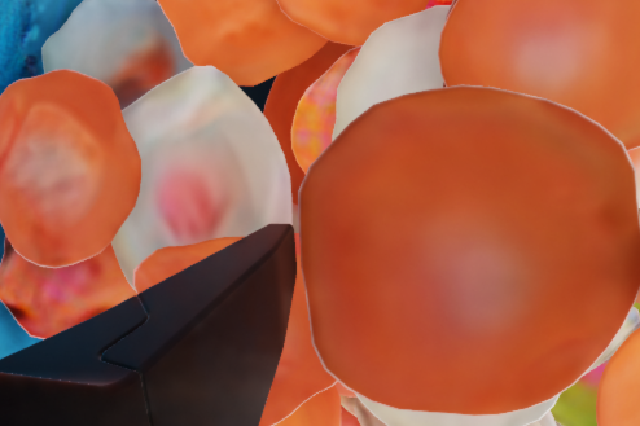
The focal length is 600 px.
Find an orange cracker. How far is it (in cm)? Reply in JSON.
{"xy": [53, 140], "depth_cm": 18.9}
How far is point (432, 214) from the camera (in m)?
0.10
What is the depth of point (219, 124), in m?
0.17
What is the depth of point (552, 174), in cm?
10.2
